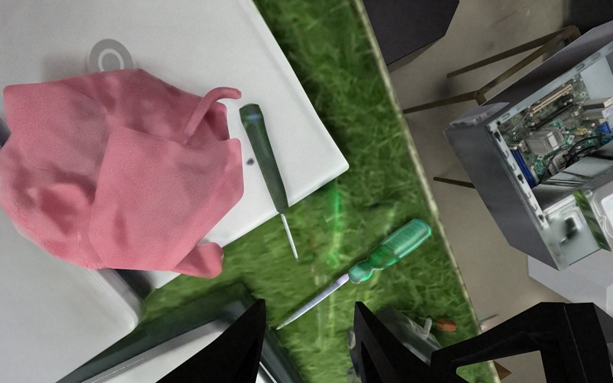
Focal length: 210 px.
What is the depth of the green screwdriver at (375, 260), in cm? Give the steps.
Real span ≈ 16.0 cm
Opposite edges: (288, 323), (427, 224)
Span in the image = sqrt((427 - 288)^2 + (323 - 224)^2) = 171 px
Depth = focal length * real span / span in the image = 210 * 16.0 / 171 = 19.6 cm
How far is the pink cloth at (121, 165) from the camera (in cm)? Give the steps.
Real span ≈ 13.6 cm
Opposite edges: (113, 268), (129, 68)
Span in the image = sqrt((129 - 113)^2 + (268 - 68)^2) = 201 px
Depth = focal length * real span / span in the image = 210 * 13.6 / 201 = 14.2 cm
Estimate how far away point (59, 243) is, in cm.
14.6
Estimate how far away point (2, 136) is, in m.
0.170
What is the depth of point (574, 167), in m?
0.449
